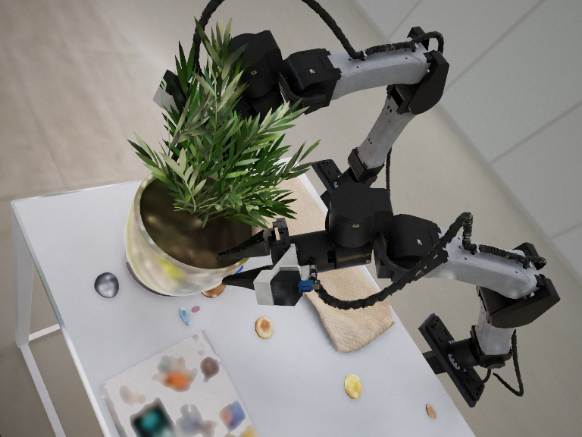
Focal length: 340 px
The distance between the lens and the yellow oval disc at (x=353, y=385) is sixty-four centimetres.
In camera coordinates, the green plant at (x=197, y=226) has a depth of forty-eight centimetres.
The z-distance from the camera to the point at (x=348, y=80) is fifty-two centimetres.
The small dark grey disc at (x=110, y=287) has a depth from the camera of fifty centimetres.
